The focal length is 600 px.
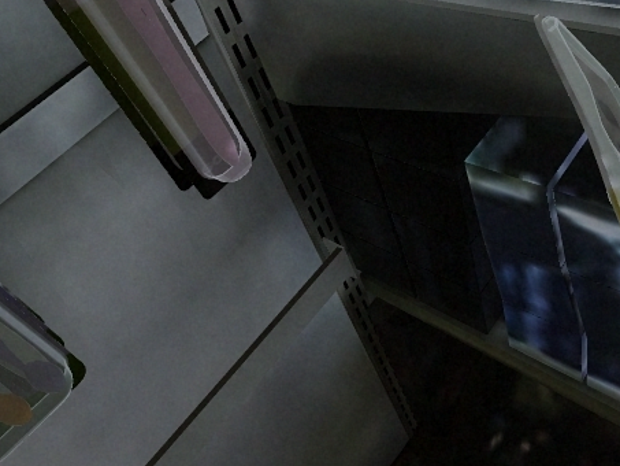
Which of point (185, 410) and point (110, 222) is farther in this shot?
point (185, 410)

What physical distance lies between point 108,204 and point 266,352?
6.94 inches

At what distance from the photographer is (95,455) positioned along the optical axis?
409 millimetres

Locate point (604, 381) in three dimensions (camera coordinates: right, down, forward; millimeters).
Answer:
(200, 101, 394)

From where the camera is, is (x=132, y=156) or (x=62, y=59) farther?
(x=132, y=156)

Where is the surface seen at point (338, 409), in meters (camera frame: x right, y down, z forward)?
(0.031, 0.185, 0.628)

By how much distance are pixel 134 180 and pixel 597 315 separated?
0.931ft

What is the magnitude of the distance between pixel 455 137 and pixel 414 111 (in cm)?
2.6

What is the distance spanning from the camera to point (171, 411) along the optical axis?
0.45m

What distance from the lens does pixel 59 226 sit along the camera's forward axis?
0.33 metres

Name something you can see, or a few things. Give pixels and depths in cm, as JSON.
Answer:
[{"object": "dark blue box", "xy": [553, 340], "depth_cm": 39.9}]

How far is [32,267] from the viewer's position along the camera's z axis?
0.33 m

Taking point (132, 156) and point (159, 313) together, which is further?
point (159, 313)

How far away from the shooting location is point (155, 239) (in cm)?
37.9

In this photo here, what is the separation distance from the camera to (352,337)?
0.60 meters

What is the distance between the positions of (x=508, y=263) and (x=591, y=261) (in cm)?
6.2

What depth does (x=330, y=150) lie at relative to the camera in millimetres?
415

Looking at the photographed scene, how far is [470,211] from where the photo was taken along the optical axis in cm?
36.3
